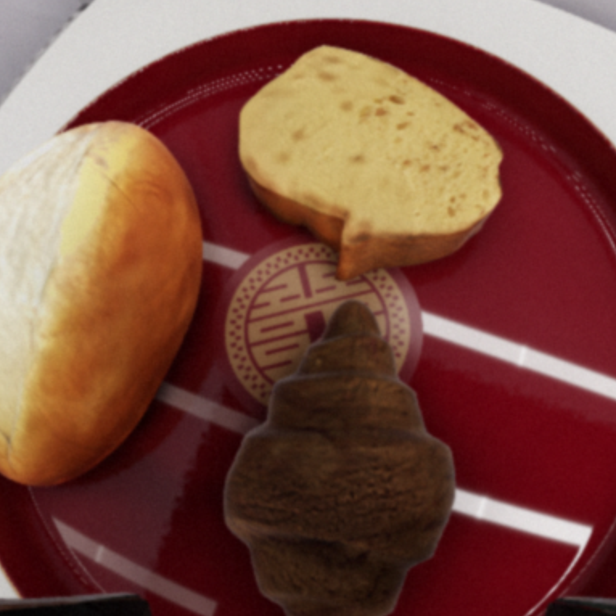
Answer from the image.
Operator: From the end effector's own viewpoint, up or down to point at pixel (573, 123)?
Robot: Looks like up.
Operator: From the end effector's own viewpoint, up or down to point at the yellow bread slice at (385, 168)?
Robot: Looks like up.
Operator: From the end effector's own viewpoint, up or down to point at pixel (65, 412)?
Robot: Looks like up.
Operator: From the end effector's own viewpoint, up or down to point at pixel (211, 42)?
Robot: Looks like up.
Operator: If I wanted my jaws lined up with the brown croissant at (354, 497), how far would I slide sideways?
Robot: My estimate is 0.1 inches to the right.
